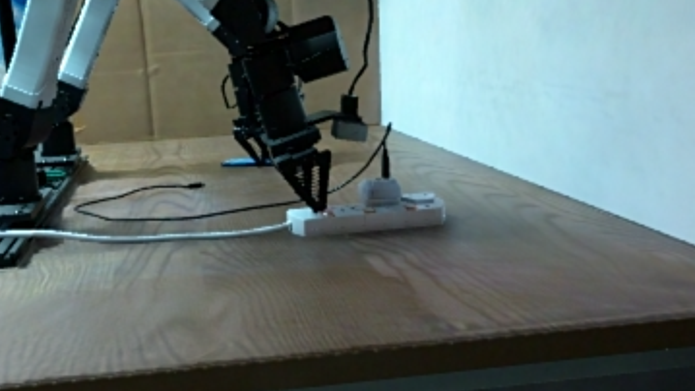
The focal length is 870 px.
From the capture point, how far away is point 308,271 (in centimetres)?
92.3

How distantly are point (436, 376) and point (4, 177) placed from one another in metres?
0.668

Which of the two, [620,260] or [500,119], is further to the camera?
[500,119]

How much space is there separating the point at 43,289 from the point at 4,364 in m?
0.220

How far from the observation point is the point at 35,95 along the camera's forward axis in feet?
3.614

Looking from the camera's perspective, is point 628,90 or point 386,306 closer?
point 386,306

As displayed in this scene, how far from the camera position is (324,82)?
2296 millimetres

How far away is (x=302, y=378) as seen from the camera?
26.78 inches

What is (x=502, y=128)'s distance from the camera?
4.917 ft

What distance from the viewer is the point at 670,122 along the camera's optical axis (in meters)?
1.002

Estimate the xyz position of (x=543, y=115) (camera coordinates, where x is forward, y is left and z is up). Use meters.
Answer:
(1.335, -0.295, 0.121)

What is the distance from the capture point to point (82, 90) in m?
1.600

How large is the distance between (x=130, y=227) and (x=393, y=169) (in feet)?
1.845

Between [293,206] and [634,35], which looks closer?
[634,35]

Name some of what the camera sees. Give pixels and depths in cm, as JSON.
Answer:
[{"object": "usb charger block", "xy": [372, 188], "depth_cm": 110.4}, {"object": "white power strip", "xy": [428, 211], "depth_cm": 110.8}]

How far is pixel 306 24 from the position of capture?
1061mm

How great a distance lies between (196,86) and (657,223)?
144.6 centimetres

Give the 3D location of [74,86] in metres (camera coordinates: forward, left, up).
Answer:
(1.596, 0.508, 0.204)
